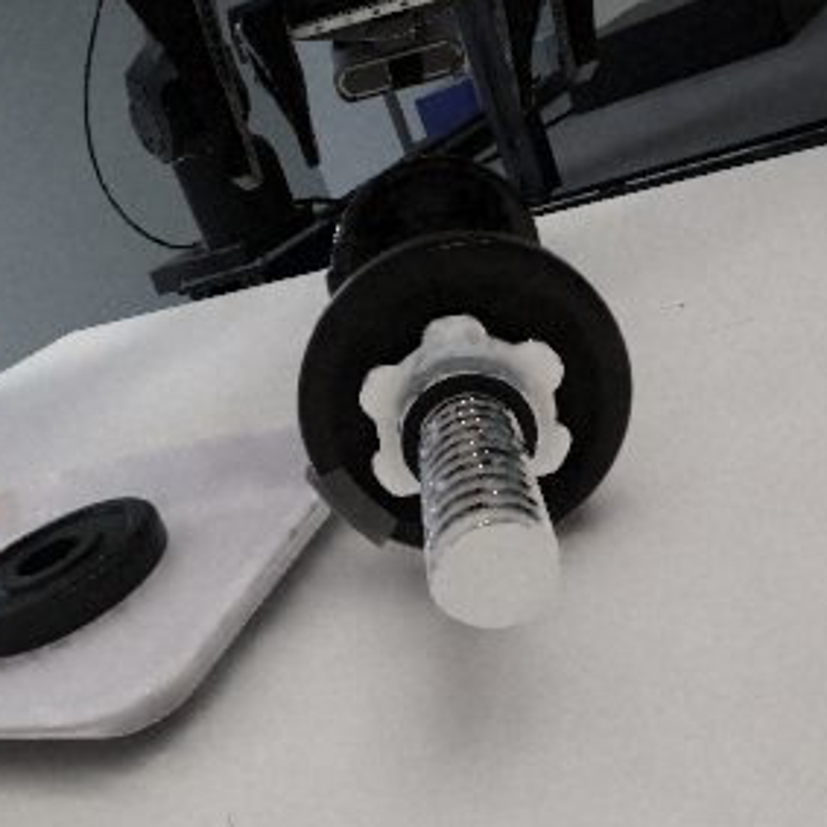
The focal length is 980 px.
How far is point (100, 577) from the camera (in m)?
0.36
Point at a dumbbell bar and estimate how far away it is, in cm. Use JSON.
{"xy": [466, 530], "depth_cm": 18.9}
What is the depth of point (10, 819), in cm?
27.9
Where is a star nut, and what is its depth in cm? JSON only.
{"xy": [518, 381], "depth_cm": 25.7}
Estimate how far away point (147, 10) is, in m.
0.29
